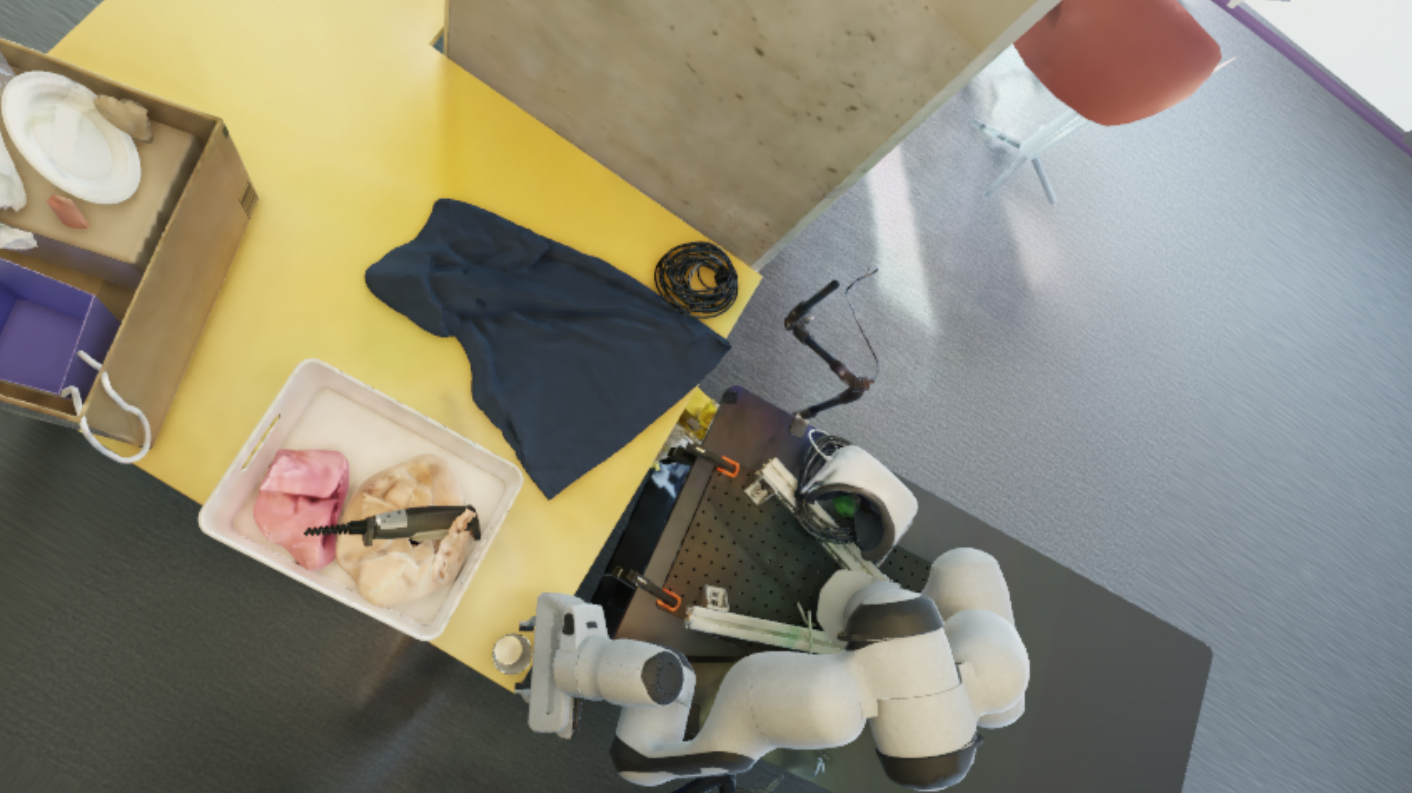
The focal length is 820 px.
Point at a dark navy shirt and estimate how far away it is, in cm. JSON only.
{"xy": [596, 339], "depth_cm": 151.7}
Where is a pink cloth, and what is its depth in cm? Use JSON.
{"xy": [294, 506], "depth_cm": 128.1}
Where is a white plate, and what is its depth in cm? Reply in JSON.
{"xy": [64, 109], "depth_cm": 114.5}
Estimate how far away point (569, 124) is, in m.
1.54
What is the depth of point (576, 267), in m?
1.53
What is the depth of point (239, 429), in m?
1.34
